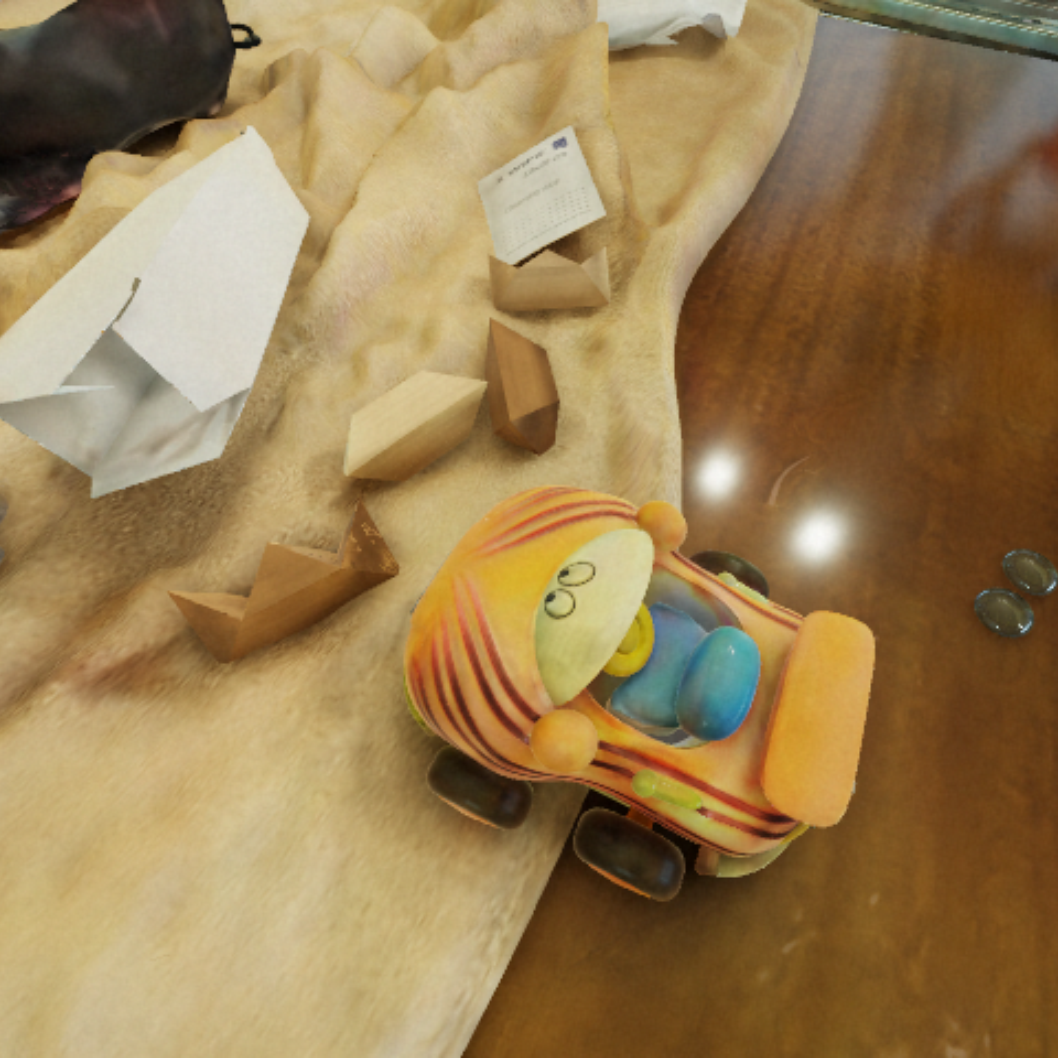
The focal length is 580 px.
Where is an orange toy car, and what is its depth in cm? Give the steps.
Pixel: (594, 602)
Edges: (422, 593), (852, 789)
Span in pixels = sqrt((852 - 422)^2 + (789 - 593)^2) = 473 px
True span: about 10.8 cm
Distance from the camera = focal length * true span / span in pixels = 580 * 10.8 / 473 = 13.2 cm
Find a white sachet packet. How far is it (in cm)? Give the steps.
Pixel: (547, 188)
Edges: (487, 224), (588, 170)
Span in pixels = sqrt((588 - 487)^2 + (224 - 170)^2) = 115 px
True span: about 6.0 cm
Distance from the camera = focal length * true span / span in pixels = 580 * 6.0 / 115 = 30.3 cm
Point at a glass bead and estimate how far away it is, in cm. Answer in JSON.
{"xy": [1032, 571], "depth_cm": 21.0}
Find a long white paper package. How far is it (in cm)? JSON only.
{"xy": [126, 382], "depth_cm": 20.7}
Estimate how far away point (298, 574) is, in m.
0.178
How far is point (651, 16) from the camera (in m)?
0.426
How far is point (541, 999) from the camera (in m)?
0.147
